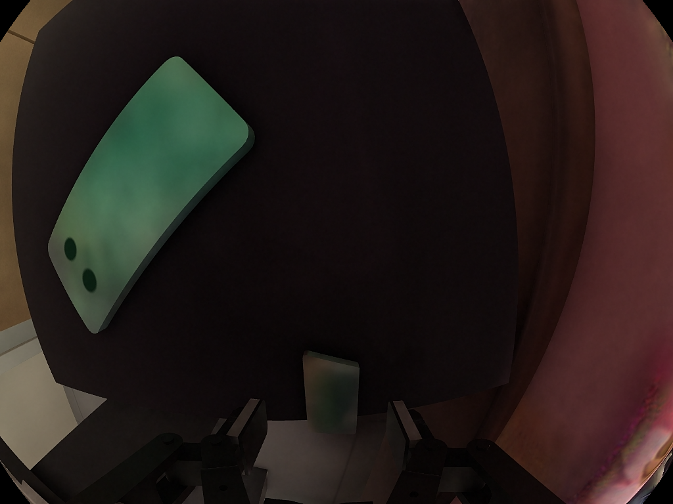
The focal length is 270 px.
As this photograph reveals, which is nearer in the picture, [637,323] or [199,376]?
[637,323]

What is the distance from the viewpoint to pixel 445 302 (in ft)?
0.45

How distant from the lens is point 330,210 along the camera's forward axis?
0.13 m

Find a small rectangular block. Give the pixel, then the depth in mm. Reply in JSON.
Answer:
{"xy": [329, 415], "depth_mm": 141}

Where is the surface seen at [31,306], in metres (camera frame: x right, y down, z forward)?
(-0.302, 0.054, 0.144)

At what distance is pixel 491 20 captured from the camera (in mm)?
177

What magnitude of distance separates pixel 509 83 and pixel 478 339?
0.21 meters

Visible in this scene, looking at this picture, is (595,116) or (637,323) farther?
(595,116)

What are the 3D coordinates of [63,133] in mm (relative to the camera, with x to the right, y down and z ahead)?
(-216, -94, 123)

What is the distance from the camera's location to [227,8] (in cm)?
11.3

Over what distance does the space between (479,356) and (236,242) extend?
15.5 centimetres

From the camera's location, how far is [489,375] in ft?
0.47

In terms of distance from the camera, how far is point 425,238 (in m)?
0.13

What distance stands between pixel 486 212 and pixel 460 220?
17 millimetres

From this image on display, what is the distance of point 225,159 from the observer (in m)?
0.12

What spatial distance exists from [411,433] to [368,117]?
14.5cm

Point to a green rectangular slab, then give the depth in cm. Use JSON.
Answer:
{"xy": [139, 218], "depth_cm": 12.0}

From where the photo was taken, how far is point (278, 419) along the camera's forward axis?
15.0cm
